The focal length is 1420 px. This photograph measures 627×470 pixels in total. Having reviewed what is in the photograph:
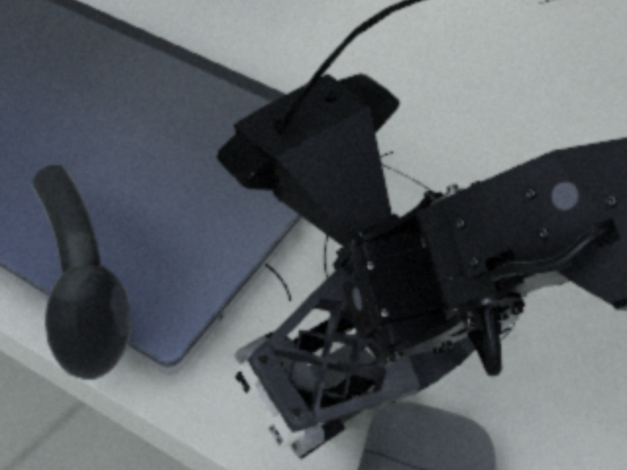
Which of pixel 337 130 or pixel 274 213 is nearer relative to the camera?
pixel 337 130

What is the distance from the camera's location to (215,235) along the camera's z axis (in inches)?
34.91

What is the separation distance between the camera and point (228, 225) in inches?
35.11

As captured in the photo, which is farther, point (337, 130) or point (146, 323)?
point (146, 323)

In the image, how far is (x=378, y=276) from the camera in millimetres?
620

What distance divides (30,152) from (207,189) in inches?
4.98

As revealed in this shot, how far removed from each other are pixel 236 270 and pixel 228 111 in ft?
0.463

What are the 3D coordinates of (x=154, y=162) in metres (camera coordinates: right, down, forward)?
(-0.105, -0.048, 0.930)

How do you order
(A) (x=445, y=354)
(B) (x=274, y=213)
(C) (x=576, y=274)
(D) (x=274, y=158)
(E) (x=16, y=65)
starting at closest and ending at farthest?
(C) (x=576, y=274), (D) (x=274, y=158), (A) (x=445, y=354), (B) (x=274, y=213), (E) (x=16, y=65)

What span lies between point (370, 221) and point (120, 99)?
34.9 cm

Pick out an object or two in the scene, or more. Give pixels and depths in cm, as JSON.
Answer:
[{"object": "mouse", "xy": [425, 461], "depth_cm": 75.6}]

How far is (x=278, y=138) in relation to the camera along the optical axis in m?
0.665

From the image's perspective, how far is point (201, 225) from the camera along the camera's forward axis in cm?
89.2

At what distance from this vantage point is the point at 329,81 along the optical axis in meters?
0.691

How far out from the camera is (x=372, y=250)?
0.632m

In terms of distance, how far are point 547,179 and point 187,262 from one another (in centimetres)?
35.4

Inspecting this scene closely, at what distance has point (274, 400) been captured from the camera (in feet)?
2.205

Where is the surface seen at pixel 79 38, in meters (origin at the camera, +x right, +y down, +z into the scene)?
(-0.169, -0.142, 1.015)
